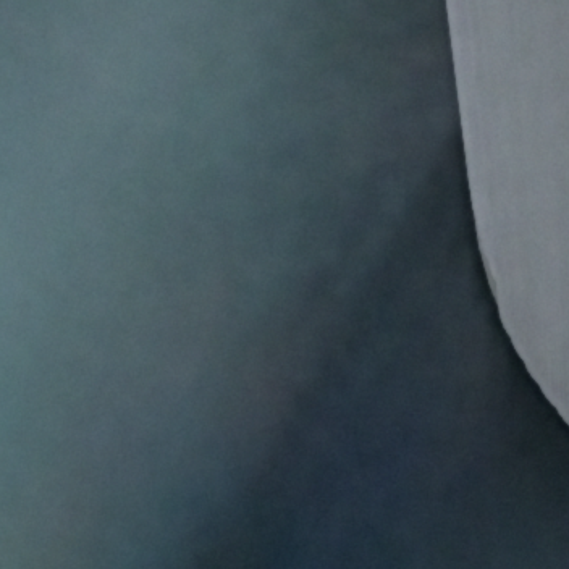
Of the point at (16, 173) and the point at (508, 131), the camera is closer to the point at (508, 131).
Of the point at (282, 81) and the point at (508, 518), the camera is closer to the point at (508, 518).
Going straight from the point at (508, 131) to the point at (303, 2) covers 30 cm.
